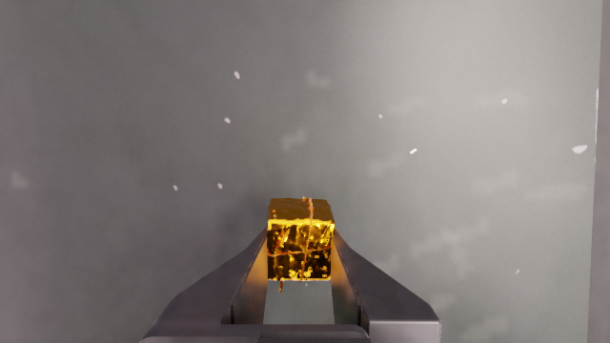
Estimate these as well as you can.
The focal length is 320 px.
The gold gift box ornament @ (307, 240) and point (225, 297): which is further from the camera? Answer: the gold gift box ornament @ (307, 240)
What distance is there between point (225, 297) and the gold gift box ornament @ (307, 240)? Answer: 5.8 cm
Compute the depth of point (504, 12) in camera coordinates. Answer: It's 20.7 cm away.
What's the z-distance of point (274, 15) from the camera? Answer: 21.1 cm or so.
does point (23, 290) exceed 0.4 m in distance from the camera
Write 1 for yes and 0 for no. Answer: 0
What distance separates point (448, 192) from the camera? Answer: About 23.0 cm from the camera.
